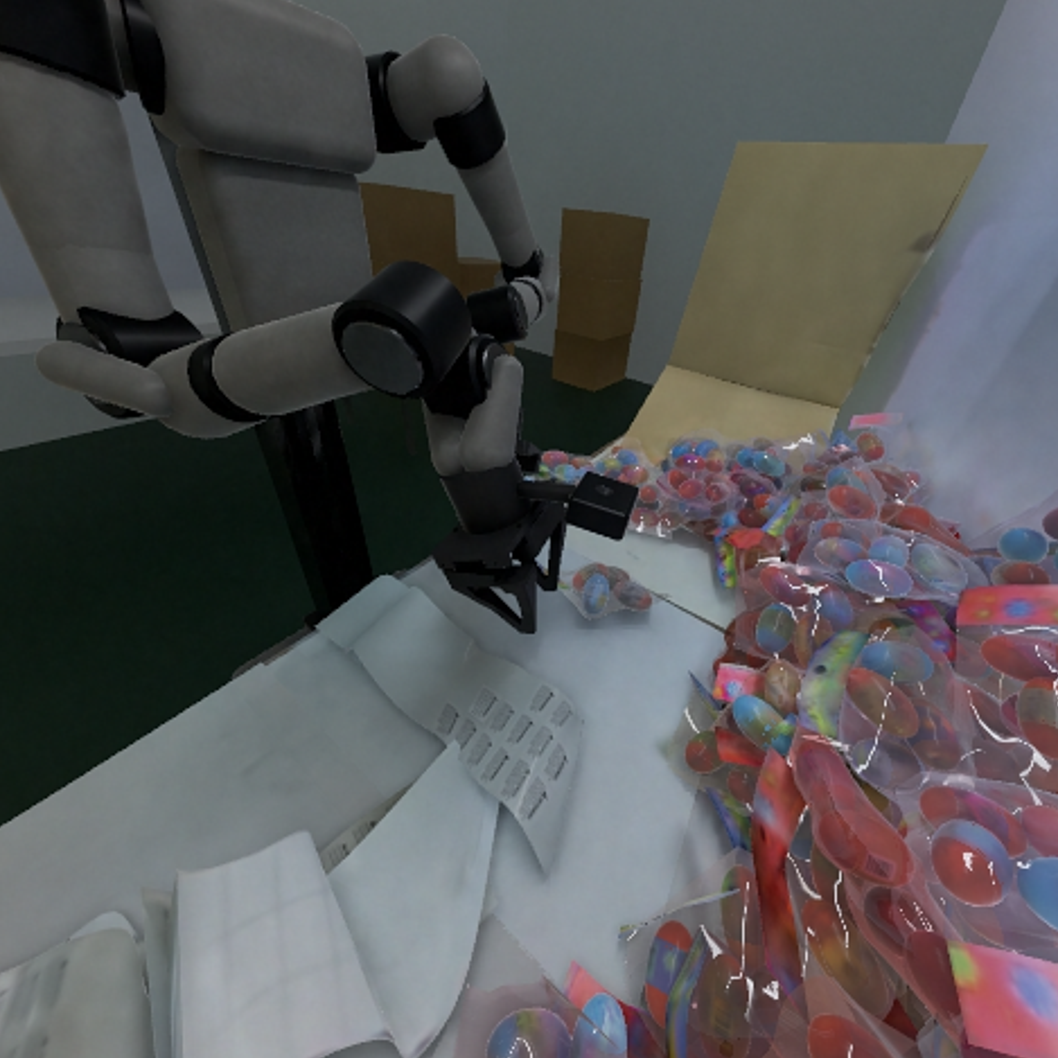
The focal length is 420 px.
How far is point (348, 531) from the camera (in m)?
0.863
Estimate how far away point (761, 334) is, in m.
0.752
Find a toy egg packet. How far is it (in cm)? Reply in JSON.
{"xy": [601, 1054], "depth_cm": 20.3}
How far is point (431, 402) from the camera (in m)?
0.295
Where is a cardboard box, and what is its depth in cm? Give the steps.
Position in the image: (790, 350)
Edges: (704, 246), (881, 335)
Size in pixels = sqrt((881 - 704)^2 + (335 - 246)^2) = 198 px
Real size: about 33.6 cm
Distance from the camera = focal length * real size / size in pixels = 420 * 33.6 / 198 = 71.3 cm
